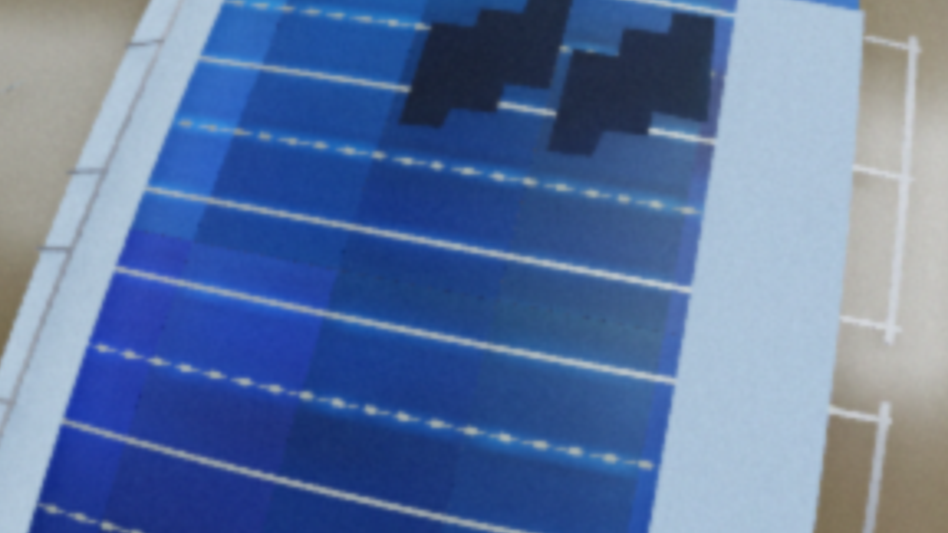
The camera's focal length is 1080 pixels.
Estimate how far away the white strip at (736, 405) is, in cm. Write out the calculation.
True size ≈ 3.1 cm
Edges: (672, 394), (825, 421)
Apparent size = √((825 − 672)² + (421 − 394)²) = 155 px
Depth = focal length × true size ÷ apparent size = 1080 × 3.1 ÷ 155 = 21.6 cm
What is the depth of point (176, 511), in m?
0.200
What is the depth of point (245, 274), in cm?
22.2
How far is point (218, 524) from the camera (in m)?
0.199
